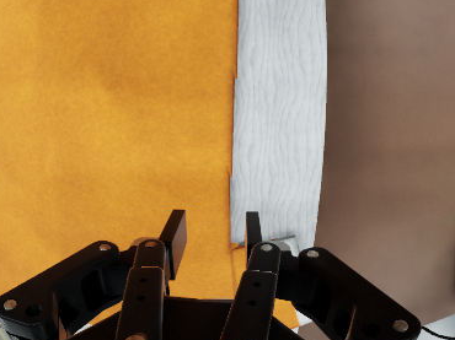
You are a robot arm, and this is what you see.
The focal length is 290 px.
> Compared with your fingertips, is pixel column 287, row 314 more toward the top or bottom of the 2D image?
Bottom
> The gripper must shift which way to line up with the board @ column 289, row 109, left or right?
right
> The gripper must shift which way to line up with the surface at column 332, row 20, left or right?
right
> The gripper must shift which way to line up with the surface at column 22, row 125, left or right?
left
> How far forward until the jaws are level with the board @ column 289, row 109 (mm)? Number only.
45
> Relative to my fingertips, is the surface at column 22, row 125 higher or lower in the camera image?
Higher
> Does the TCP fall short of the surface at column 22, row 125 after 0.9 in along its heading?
Yes
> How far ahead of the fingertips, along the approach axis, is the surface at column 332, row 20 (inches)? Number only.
5.6
